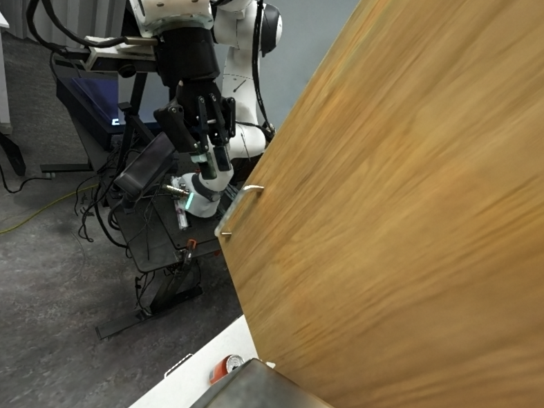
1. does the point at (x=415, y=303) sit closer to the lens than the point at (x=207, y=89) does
yes
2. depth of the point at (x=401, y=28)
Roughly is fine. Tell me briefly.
Depth: 21 cm.
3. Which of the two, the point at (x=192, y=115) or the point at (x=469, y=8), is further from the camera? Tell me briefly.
Probably the point at (x=192, y=115).
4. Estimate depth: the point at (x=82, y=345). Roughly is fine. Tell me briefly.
Maybe 130 cm.
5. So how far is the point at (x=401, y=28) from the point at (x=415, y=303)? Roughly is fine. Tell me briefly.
approx 21 cm
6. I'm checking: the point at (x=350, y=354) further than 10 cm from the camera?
yes
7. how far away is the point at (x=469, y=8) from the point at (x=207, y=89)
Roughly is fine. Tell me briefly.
Close to 28 cm.
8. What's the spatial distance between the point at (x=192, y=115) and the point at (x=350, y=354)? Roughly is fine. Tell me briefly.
About 31 cm apart.
